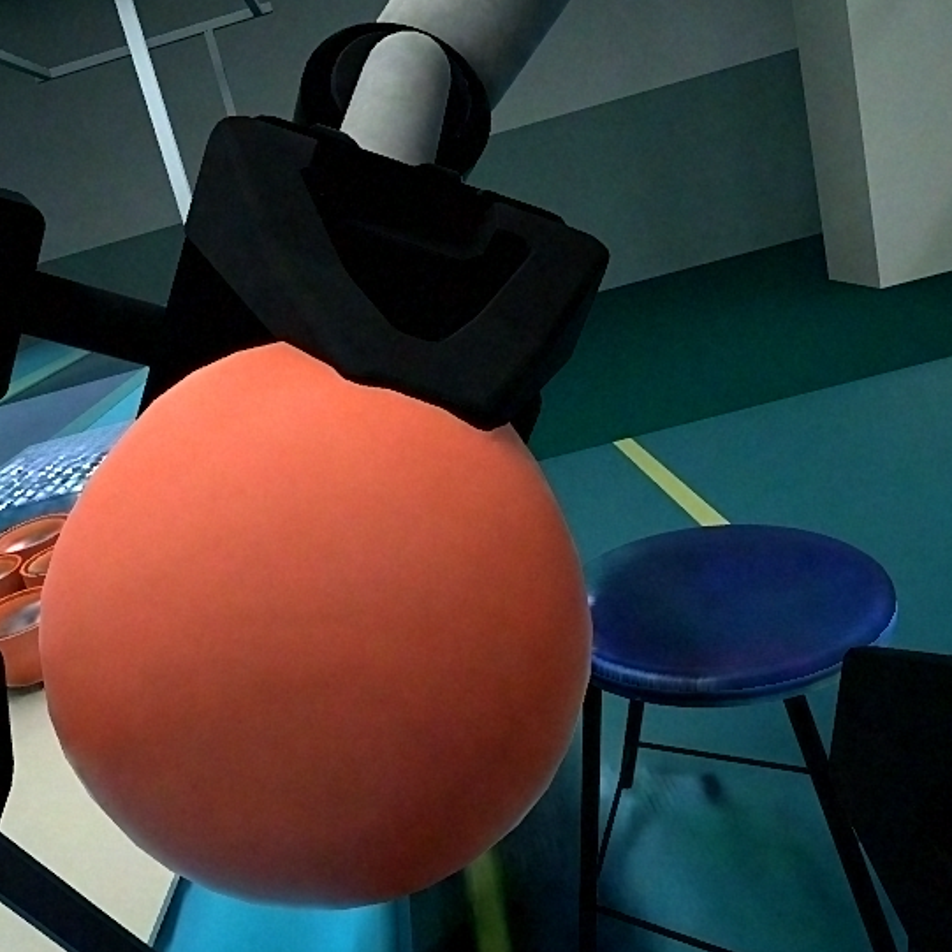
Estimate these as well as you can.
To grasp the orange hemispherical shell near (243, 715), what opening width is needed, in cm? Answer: About 4.9 cm.
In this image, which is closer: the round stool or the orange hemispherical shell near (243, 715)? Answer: The orange hemispherical shell.
